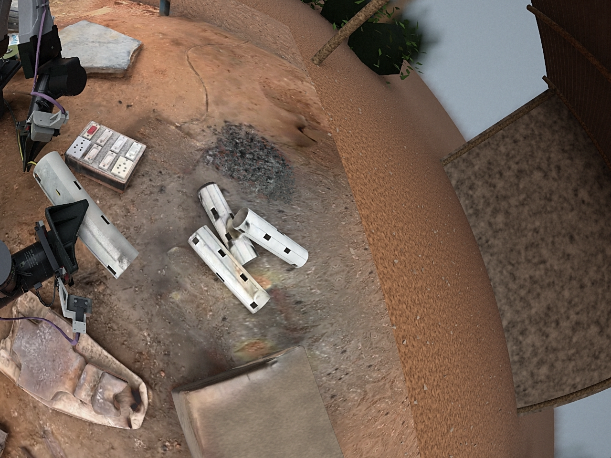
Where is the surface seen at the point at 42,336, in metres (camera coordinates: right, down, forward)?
(-0.472, 0.193, 0.272)

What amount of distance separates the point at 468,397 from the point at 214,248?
171.0cm

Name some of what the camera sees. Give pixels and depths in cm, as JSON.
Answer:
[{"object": "switch box", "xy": [96, 141], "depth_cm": 49.4}]

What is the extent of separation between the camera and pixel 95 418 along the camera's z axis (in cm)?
28.0

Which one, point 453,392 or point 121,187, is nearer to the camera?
point 121,187

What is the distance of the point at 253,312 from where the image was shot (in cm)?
59.6

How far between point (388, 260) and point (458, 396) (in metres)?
0.938

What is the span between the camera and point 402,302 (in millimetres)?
1080

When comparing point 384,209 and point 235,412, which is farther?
point 384,209

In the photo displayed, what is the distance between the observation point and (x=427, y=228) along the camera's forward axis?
176.4cm

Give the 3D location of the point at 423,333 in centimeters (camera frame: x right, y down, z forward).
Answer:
(56.0, 49.7, 110.0)

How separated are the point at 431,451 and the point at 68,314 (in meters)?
1.311

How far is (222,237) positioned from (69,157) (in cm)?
45.5

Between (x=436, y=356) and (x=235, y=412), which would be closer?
(x=235, y=412)

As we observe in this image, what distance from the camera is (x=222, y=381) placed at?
1.297 ft

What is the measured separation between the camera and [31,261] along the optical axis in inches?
8.38

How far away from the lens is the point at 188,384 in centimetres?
43.9

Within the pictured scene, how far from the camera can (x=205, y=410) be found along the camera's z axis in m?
0.348
